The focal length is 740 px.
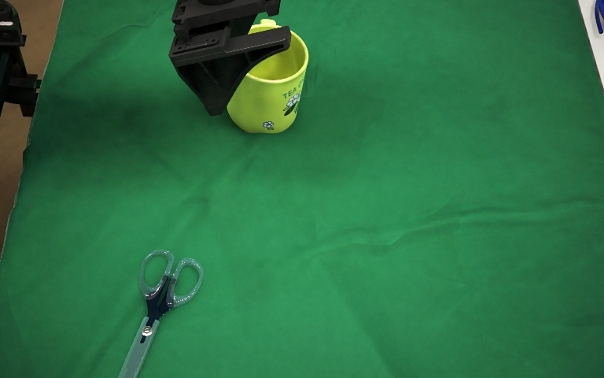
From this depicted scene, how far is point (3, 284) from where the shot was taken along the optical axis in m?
0.715

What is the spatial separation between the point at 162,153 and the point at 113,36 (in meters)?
0.179

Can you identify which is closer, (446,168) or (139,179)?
(139,179)

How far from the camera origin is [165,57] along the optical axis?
2.927 feet

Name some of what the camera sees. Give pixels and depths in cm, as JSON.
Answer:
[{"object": "scissors", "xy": [159, 312], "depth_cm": 71.5}]

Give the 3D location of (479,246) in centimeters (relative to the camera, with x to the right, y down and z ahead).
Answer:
(19.4, 6.3, 80.7)

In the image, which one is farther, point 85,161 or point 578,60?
point 578,60

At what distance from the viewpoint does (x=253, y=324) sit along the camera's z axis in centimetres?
72.4

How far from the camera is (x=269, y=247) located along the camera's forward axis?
30.51 inches

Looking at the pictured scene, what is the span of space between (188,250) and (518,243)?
362 mm

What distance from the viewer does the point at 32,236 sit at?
743 millimetres

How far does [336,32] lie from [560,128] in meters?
0.306

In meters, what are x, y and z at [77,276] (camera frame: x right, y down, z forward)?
(-0.221, 0.086, 0.727)

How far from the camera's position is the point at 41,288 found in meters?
0.712

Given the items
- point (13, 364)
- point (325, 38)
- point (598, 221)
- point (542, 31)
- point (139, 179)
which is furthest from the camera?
point (542, 31)

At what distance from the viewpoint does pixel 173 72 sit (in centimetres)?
88.3

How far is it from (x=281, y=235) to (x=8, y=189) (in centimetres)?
103.2

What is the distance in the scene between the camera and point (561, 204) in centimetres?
85.1
